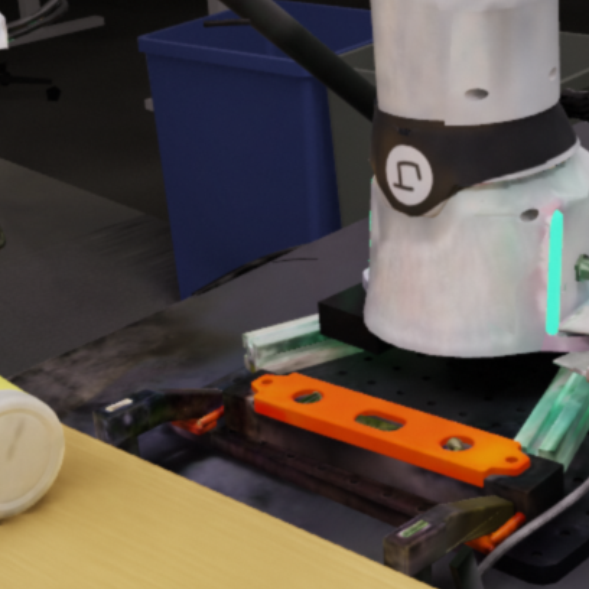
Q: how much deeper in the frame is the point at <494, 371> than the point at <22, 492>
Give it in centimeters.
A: Approx. 18.8 centimetres.
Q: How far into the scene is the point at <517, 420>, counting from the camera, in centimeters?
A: Approx. 92.1 centimetres.
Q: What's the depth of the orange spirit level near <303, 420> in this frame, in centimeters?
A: Approx. 88.3 centimetres.
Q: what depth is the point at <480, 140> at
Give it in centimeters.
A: Approx. 85.9 centimetres.
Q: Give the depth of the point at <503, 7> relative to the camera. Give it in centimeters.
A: Approx. 83.3 centimetres.
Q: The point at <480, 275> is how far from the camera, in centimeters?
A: Approx. 88.6 centimetres.
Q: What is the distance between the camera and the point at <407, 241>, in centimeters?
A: Approx. 89.8 centimetres.
